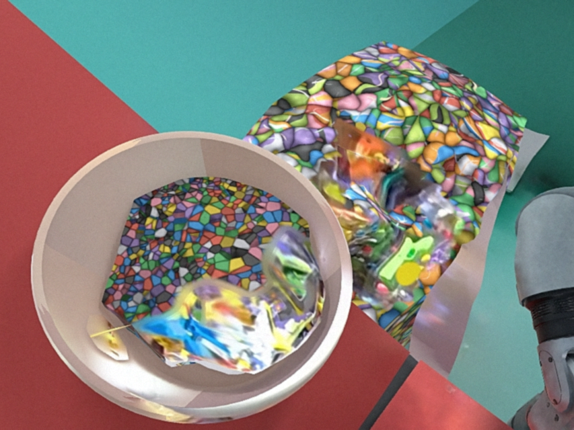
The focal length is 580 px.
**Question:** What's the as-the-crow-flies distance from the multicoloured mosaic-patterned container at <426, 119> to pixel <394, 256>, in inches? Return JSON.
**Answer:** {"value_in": 12.4}

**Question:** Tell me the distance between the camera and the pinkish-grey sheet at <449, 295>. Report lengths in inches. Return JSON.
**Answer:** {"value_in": 39.3}

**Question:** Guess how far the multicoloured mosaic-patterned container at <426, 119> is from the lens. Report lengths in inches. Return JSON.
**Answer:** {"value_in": 47.2}

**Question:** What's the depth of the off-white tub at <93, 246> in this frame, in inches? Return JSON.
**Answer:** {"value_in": 30.5}

